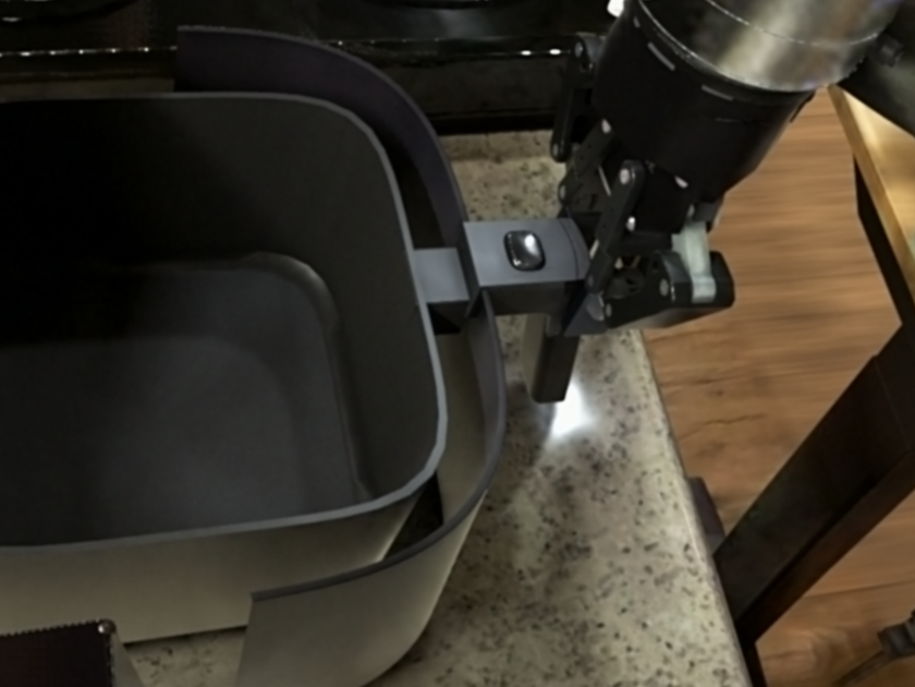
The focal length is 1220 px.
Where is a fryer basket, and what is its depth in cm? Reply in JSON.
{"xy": [137, 312], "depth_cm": 60.0}
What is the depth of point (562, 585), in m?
0.57
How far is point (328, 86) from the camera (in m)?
0.58
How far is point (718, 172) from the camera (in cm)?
42.8
